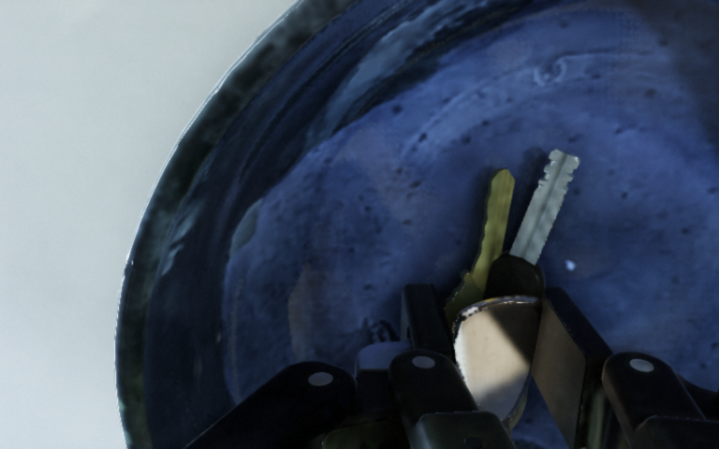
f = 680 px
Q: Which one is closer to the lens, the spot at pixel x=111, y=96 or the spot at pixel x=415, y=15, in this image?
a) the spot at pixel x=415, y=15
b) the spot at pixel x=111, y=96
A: a) the spot at pixel x=415, y=15
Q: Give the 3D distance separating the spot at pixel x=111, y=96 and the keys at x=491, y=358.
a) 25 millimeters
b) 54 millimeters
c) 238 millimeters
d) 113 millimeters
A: d) 113 millimeters
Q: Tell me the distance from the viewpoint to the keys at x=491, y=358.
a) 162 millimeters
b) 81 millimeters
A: a) 162 millimeters
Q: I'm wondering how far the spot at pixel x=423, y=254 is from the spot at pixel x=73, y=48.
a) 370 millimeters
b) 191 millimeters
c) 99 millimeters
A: c) 99 millimeters
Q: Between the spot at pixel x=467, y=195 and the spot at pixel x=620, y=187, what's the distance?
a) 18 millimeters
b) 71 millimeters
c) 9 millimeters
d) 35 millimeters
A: d) 35 millimeters
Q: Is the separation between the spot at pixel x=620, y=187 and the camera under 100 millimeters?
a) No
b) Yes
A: a) No
